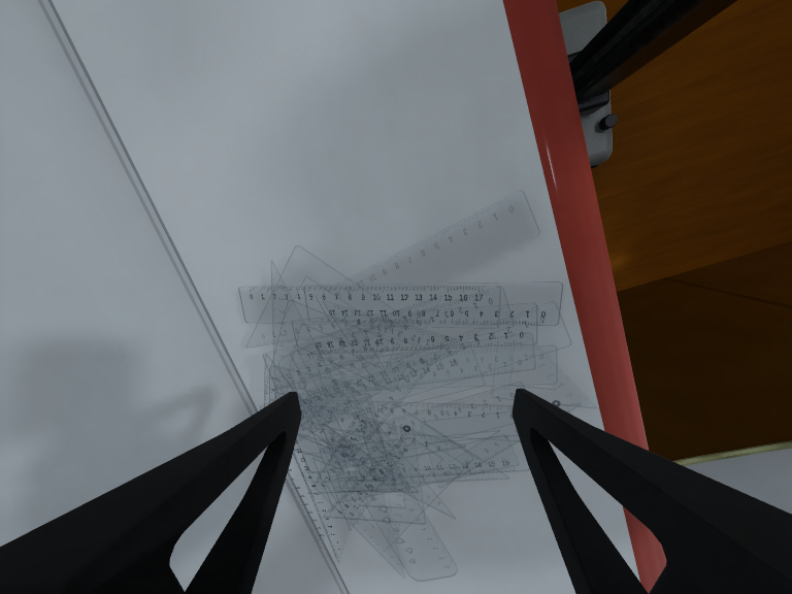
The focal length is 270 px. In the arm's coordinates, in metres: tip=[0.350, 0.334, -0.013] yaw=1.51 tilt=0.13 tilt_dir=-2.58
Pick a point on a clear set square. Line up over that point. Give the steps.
Clear set square: pixel (329, 349)
Going straight down, the gripper lands at: (411, 332)
Gap right in the image ~ -0.057 m
Gap up in the image ~ -0.013 m
Image right, in the arm's axes = (cos(yaw), sin(yaw)) = (cos(1.51), sin(1.51)) = (0.061, 0.998)
Image up, in the arm's axes = (-sin(yaw), cos(yaw)) = (-0.998, 0.061)
Move = gap right * image right + gap up * image up = -0.057 * (0.061, 0.998) + (-0.013) * (-0.998, 0.061) = (0.009, -0.058) m
New position = tip + move = (0.350, 0.334) + (0.009, -0.058) = (0.359, 0.276) m
Distance to move = sqrt(0.009**2 + (-0.058)**2) = 0.059 m
Lined up before the move (within 0.02 m)? 0.059 >= 0.02, so no
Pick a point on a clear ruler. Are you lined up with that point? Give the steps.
Clear ruler: pixel (361, 453)
Going straight down, the gripper lands at: (411, 332)
Gap right in the image ~ -0.038 m
Gap up in the image ~ -0.098 m
Image right, in the arm's axes = (cos(yaw), sin(yaw)) = (cos(1.51), sin(1.51)) = (0.061, 0.998)
Image up, in the arm's axes = (-sin(yaw), cos(yaw)) = (-0.998, 0.061)
Move = gap right * image right + gap up * image up = -0.038 * (0.061, 0.998) + (-0.098) * (-0.998, 0.061) = (0.095, -0.044) m
New position = tip + move = (0.350, 0.334) + (0.095, -0.044) = (0.445, 0.290) m
Distance to move = sqrt(0.095**2 + (-0.044)**2) = 0.105 m
Lined up (within 0.02 m)? 0.105 >= 0.02, so no
